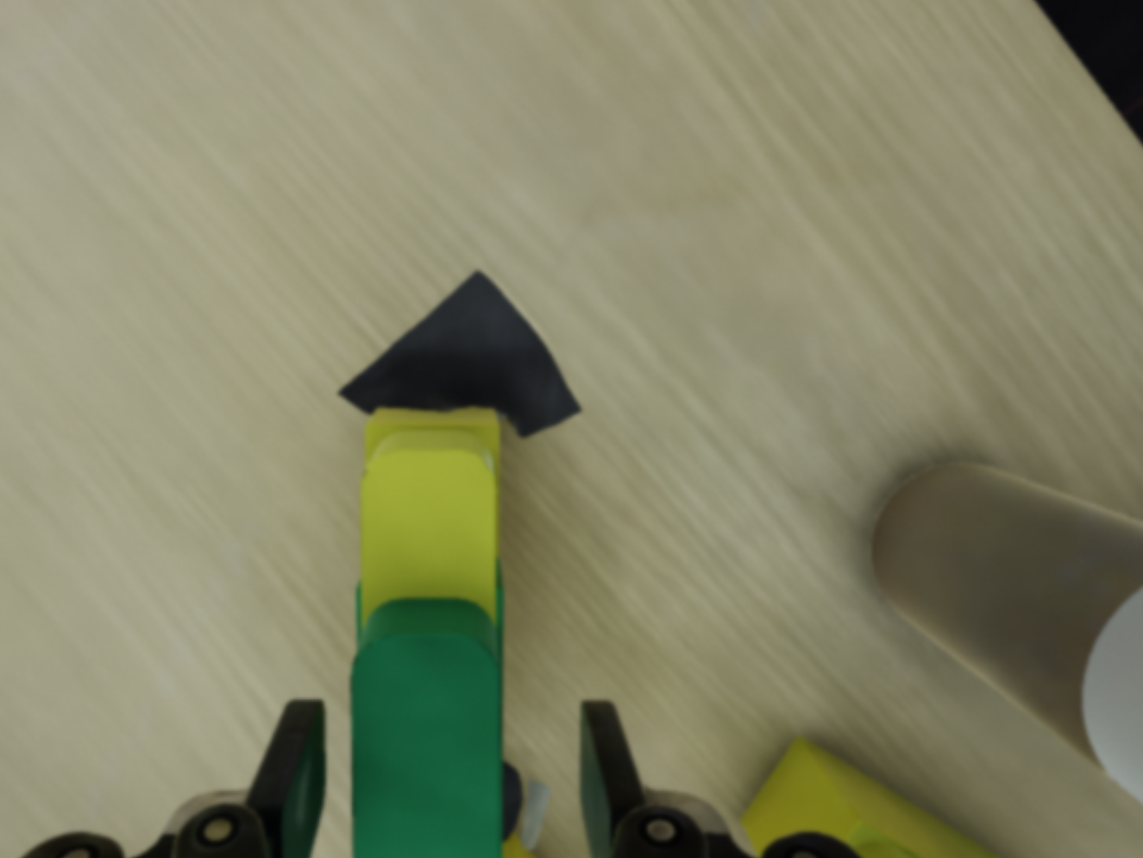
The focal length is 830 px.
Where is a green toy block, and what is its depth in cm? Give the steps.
Position in the image: (448, 696)
Endpoints: (349, 713), (501, 713)
Size in pixels = 501 - 349 = 152 px
Physical size ≈ 2.8 cm
Depth = focal length · physical size / size in pixels = 830 · 2.8 / 152 = 15.3 cm
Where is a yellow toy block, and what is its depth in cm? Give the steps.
Position in the image: (429, 507)
Endpoints: (360, 515), (499, 515)
Size in pixels = 499 - 360 = 139 px
Physical size ≈ 2.9 cm
Depth = focal length · physical size / size in pixels = 830 · 2.9 / 139 = 17.3 cm
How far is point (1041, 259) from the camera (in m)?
0.227
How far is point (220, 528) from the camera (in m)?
0.231
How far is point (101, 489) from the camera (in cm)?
22.9
